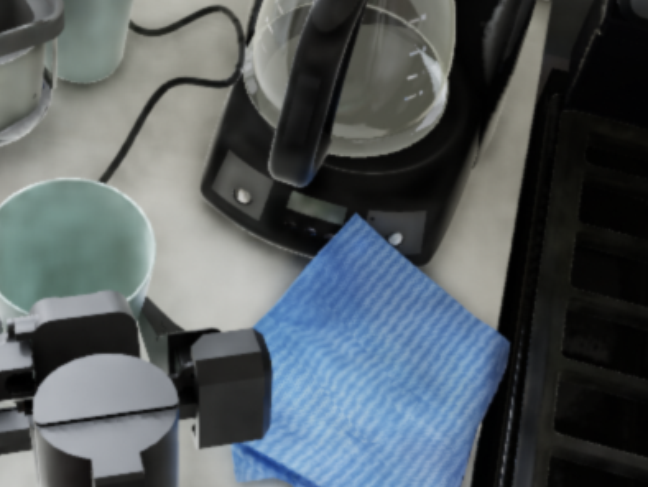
**Question:** How far are the glass coffee carafe at [336, 40] and point [405, 402] from each other? Roughly is fine. Use a full sentence.
**Answer:** Taking depth into account, the glass coffee carafe at [336, 40] and point [405, 402] are 9 in apart.

**Question:** camera to the grate at [561, 226] distance pls
Roughly is fine. Use a full sentence.
**Answer:** From the viewpoint of this photo, the grate at [561, 226] is 32 in away.

**Question:** 20 in — is the glass coffee carafe at [336, 40] closer than that to the camera? Return a boolean.
**Answer:** False

